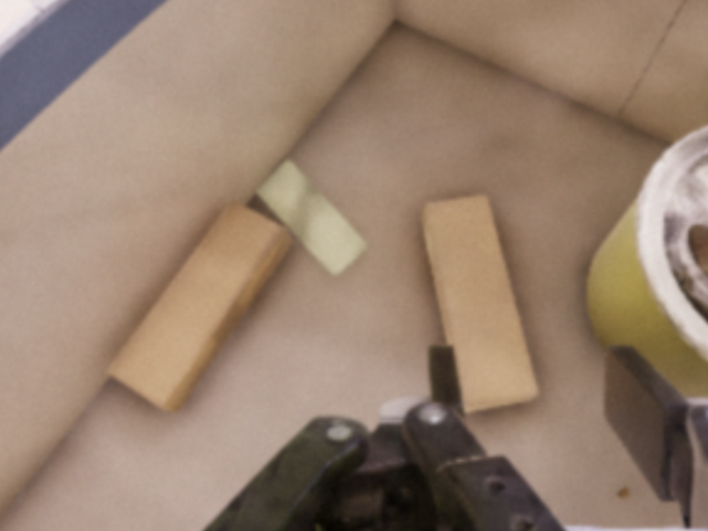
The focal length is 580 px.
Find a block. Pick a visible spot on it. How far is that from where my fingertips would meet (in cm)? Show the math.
Where the fingertips would meet: at (526, 376), depth ≈ 16.2 cm
Block: at (465, 275), depth ≈ 21.1 cm
Ahead = object depth − fingertip depth = 21.1 − 16.2 = 4.9 cm
Right of the fingertips ≈ -1.0 cm
Down from the fingertips ≈ -2.2 cm
Total distance = √(ahead² + right² + down²) = √(4.9² + (-1.0)² + (-2.2)²) = 5.5 cm
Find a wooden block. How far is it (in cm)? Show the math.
Location: (230, 287)
Edge pixels: (140, 393), (263, 217)
Span in the image = √((263 − 140)² + (393 − 217)²) = 215 px
Physical span ≈ 7.4 cm
Distance = focal length × physical span / span in the image = 580 × 7.4 / 215 = 20.0 cm
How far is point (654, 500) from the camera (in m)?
0.19
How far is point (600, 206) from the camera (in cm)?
23.7
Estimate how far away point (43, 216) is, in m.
0.16
